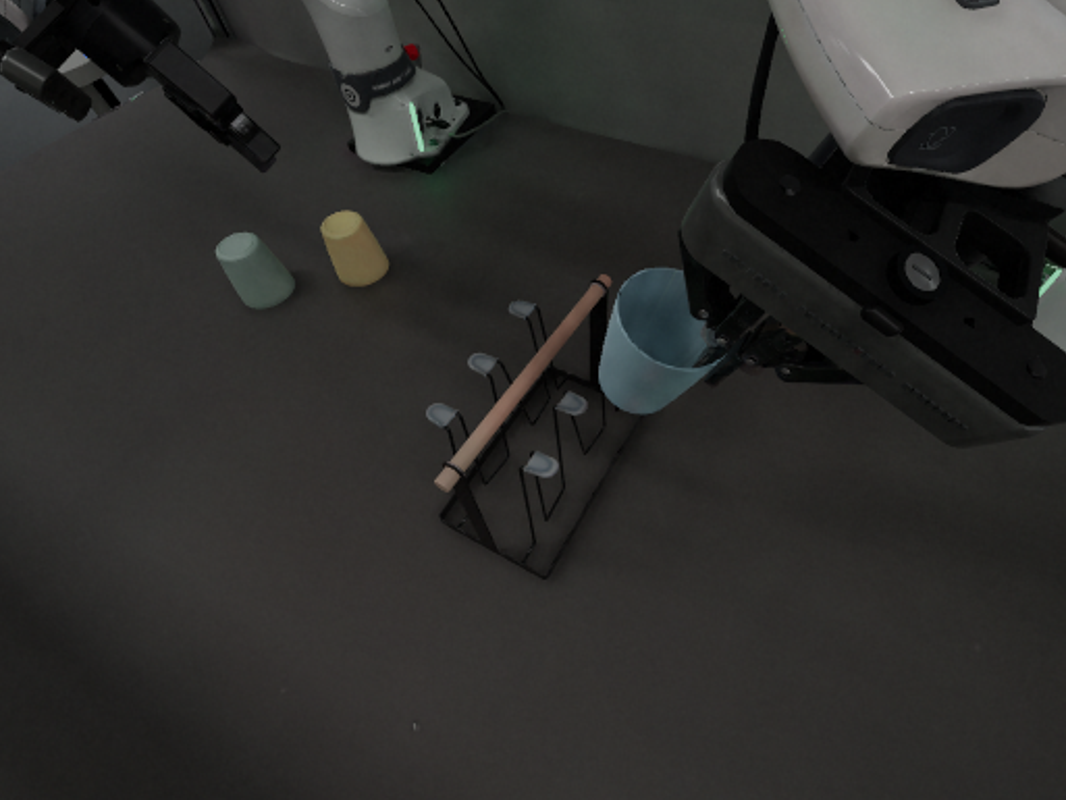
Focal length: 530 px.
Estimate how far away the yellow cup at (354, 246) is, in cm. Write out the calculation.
Real span ≈ 6.9 cm
Endpoints: (330, 259), (375, 236)
Apparent span = √((375 - 330)² + (259 - 236)²) = 51 px
Distance = focal length × real span / apparent span = 530 × 6.9 / 51 = 71.7 cm
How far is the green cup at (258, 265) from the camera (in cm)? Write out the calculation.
Real span ≈ 6.8 cm
Endpoints: (232, 285), (274, 254)
Apparent span = √((274 - 232)² + (285 - 254)²) = 52 px
Distance = focal length × real span / apparent span = 530 × 6.8 / 52 = 69.3 cm
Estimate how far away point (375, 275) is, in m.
0.767
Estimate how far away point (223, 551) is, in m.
0.559
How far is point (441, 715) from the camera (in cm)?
46.7
